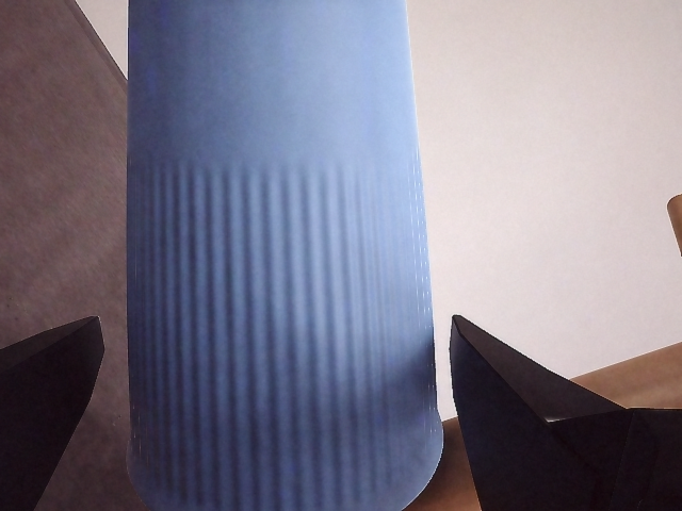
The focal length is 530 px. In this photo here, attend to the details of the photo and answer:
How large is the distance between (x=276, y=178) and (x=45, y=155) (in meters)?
0.366

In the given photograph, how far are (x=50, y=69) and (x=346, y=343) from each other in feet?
1.463

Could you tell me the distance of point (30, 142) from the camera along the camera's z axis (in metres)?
0.380

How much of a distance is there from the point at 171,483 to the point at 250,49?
3.43 inches

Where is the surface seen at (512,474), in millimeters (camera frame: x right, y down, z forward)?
(29, 37, 91)

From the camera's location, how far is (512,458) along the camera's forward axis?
0.091m

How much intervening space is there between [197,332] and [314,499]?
0.135 ft

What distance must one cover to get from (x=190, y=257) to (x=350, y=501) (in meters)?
0.059

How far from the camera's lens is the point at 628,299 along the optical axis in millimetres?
675

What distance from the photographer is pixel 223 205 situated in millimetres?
93

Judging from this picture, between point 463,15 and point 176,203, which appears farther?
point 463,15

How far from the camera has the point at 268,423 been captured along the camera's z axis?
10.1 centimetres

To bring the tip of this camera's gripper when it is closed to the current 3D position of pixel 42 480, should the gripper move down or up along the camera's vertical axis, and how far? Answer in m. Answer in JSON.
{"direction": "down", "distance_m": 0.026}

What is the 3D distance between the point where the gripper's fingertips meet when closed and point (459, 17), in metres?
0.484

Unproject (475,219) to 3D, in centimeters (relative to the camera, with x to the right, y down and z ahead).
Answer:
(15.8, -4.2, 62.7)

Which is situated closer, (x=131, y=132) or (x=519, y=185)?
(x=131, y=132)

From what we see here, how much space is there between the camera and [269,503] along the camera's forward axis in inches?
4.14

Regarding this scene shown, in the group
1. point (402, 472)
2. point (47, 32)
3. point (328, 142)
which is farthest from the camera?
point (47, 32)

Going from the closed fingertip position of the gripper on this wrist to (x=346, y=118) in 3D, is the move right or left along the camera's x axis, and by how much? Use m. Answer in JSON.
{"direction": "right", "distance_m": 0.017}

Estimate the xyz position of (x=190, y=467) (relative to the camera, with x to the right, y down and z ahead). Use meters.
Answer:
(-0.030, 0.043, 0.107)

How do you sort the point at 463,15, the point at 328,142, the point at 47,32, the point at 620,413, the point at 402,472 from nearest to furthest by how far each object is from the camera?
the point at 620,413, the point at 328,142, the point at 402,472, the point at 47,32, the point at 463,15

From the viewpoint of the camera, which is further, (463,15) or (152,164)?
(463,15)

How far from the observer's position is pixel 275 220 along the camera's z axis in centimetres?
9.3

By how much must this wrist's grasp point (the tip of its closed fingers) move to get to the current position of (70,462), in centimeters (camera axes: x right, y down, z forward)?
(-13.9, 9.9, 17.0)

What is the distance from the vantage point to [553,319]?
69.1cm

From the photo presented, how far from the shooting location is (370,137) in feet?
0.317
